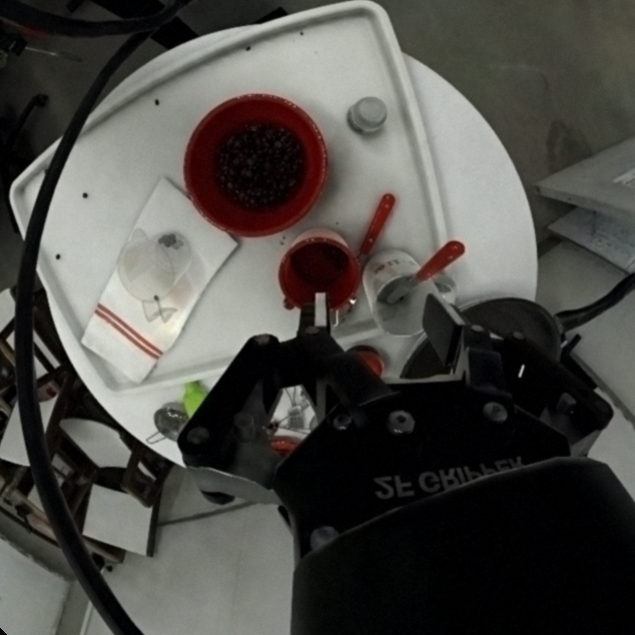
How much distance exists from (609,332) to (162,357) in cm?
109.2

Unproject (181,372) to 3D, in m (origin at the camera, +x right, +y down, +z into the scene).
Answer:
(-0.232, 0.093, 0.498)

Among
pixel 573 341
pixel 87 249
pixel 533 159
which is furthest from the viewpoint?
pixel 533 159

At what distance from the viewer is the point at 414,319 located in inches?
15.09

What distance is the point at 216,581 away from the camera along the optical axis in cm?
78.5

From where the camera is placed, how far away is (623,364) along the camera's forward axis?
523 mm

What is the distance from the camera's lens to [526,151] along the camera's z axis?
92.7 cm

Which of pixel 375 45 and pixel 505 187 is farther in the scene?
pixel 505 187

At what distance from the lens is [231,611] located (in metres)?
0.653

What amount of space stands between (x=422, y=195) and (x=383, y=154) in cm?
7.3

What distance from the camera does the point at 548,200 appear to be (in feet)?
3.319

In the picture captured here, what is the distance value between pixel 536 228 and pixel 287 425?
124.9 centimetres

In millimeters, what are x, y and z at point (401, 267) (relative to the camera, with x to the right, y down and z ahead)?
(94, -56, 342)

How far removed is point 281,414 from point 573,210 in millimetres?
1415

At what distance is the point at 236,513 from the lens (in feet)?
3.374

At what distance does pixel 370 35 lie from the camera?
0.273 meters

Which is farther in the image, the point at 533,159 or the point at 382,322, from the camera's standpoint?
the point at 533,159

